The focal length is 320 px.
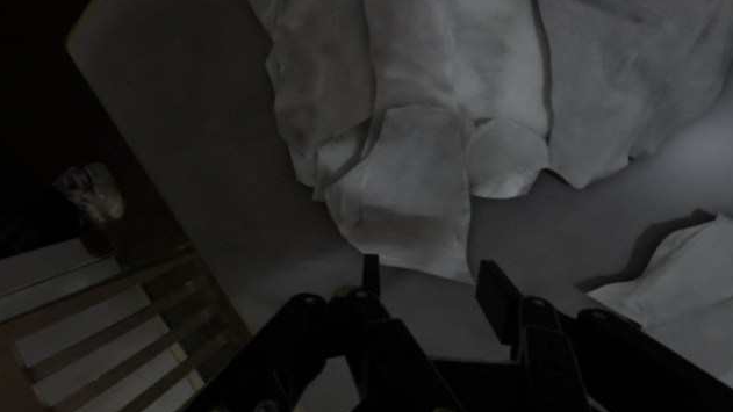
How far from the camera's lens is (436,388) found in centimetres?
7.4

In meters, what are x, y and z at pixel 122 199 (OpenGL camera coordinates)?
(-1.085, 0.031, -1.444)

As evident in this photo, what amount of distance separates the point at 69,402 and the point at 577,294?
2.152 feet

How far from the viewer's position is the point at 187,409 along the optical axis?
0.071 meters

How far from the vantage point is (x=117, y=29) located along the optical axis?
0.994 ft

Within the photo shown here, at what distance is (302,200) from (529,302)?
0.208m

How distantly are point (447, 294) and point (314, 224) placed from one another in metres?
0.129

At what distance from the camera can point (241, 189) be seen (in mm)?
304

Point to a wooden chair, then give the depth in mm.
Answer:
(9, 366), 423 mm

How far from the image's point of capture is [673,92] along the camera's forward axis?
183mm

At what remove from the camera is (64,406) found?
45.6 centimetres

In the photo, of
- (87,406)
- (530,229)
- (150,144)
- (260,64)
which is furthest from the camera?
(87,406)

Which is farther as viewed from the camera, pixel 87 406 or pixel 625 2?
pixel 87 406

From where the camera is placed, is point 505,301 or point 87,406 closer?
point 505,301

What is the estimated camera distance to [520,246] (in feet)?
0.779

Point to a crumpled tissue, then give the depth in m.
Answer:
[425,206], 0.225 m

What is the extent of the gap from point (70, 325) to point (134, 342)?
0.253 m

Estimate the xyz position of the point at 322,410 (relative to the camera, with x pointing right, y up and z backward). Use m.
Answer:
(-0.046, -0.215, -0.339)

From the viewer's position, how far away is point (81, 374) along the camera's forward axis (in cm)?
126.7
